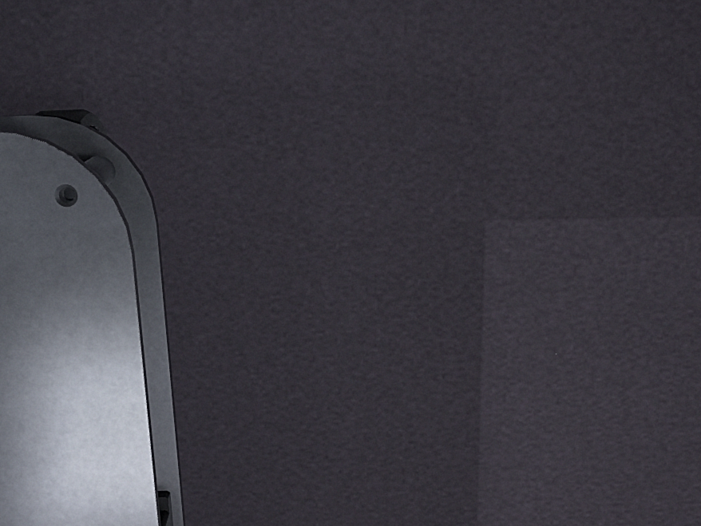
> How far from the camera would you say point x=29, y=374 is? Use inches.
approximately 21.8 in
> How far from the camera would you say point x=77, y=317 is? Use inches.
approximately 21.5 in
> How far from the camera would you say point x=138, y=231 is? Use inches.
approximately 24.3 in
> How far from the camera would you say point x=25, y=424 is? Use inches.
approximately 22.1 in
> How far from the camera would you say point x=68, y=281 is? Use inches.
approximately 21.2 in
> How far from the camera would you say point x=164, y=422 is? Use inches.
approximately 25.7 in
